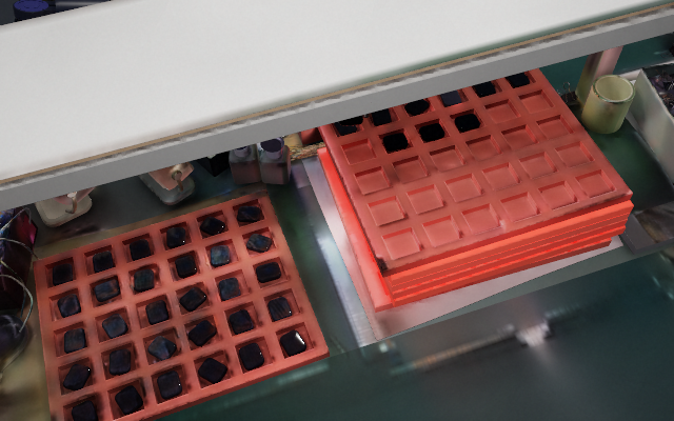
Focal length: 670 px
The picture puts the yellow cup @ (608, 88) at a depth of 1.350 m.
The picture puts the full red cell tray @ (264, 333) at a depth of 1.103 m.
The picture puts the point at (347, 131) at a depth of 1.218 m.
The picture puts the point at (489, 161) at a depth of 1.163 m.
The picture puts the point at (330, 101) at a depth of 0.759 m.
